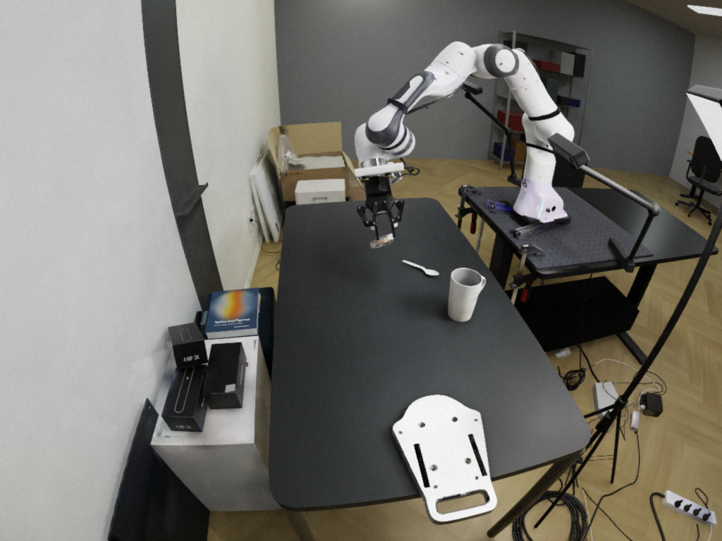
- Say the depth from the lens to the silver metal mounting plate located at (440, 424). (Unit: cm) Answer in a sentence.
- Seen from the camera, the silver metal mounting plate located at (440, 424) lies at a depth of 69.8 centimeters.
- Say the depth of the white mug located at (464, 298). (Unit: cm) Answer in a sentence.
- Seen from the camera, the white mug located at (464, 298) lies at a depth of 93.0 centimeters.
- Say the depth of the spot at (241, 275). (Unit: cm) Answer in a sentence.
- Seen from the camera, the spot at (241, 275) lies at a depth of 224.2 centimeters.
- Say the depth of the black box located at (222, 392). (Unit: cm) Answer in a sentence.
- Seen from the camera, the black box located at (222, 392) lies at a depth of 93.4 centimeters.
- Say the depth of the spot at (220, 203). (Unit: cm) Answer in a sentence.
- Seen from the camera, the spot at (220, 203) lies at a depth of 183.8 centimeters.
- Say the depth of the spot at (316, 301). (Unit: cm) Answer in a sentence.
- Seen from the camera, the spot at (316, 301) lies at a depth of 106.3 centimeters.
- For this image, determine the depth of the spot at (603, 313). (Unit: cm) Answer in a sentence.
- Relative to the camera, the spot at (603, 313) sits at a depth of 171.2 centimeters.
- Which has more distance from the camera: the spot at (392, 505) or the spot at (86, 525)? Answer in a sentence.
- Between the spot at (86, 525) and the spot at (392, 505), the object deeper in the scene is the spot at (392, 505).
